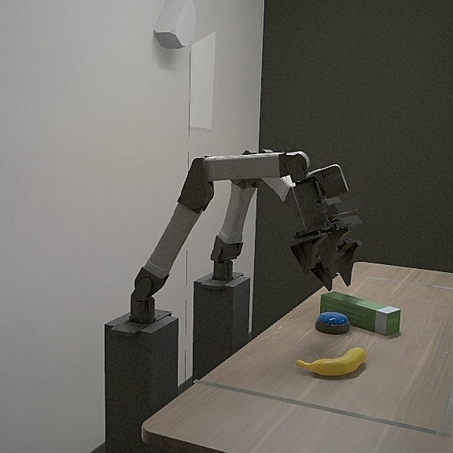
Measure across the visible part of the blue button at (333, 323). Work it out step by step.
Real size ≈ 8.5 cm
Opposite edges: (314, 323), (349, 323)
Apparent size = 349 - 314 = 35 px
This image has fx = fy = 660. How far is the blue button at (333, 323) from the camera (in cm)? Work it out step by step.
Depth = focal length · real size / apparent size = 660 · 8.5 / 35 = 160.3 cm
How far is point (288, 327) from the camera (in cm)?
168.0
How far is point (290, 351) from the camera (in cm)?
151.4
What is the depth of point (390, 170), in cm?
346.5
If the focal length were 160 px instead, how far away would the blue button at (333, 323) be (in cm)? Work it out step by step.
Depth = focal length · real size / apparent size = 160 · 8.5 / 35 = 38.9 cm
